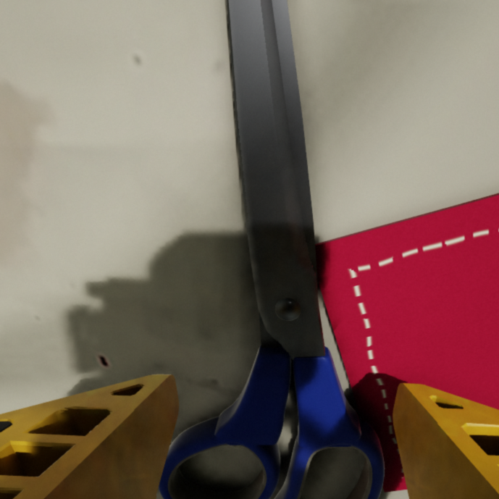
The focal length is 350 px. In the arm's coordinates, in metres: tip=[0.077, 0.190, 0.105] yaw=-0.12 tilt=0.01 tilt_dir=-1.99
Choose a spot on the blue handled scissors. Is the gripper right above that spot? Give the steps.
Blue handled scissors: at (263, 123)
Going straight down, the gripper lands at: (283, 372)
Error right in the image ≈ -0.005 m
Error up in the image ≈ 0.065 m
Image right, in the arm's axes = (cos(yaw), sin(yaw)) = (cos(-0.12), sin(-0.12)) = (0.993, -0.120)
Image up, in the arm's axes = (-sin(yaw), cos(yaw)) = (0.120, 0.993)
Move = error right * image right + error up * image up = -0.005 * (0.993, -0.120) + 0.065 * (0.120, 0.993) = (0.003, 0.065) m
Target = tip + move = (0.077, 0.190) + (0.003, 0.065) = (0.080, 0.255) m
Distance to move = sqrt(0.003^2 + 0.065^2) = 0.065 m
Lined up (within 0.02 m)? 0.065 >= 0.02, so no
